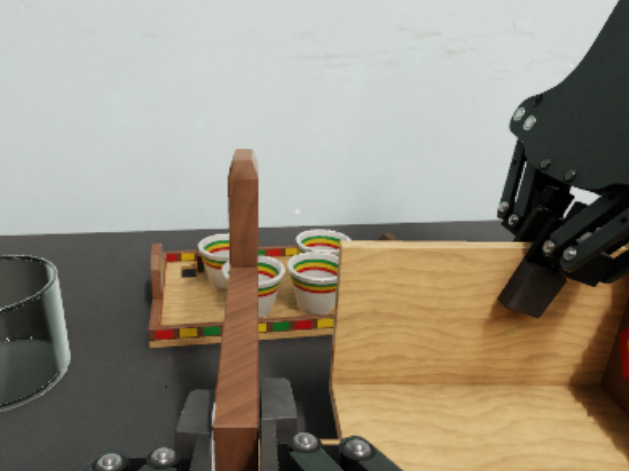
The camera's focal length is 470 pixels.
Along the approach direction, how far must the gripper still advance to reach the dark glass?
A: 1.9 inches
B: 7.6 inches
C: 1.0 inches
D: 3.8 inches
D
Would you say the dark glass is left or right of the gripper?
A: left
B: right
A
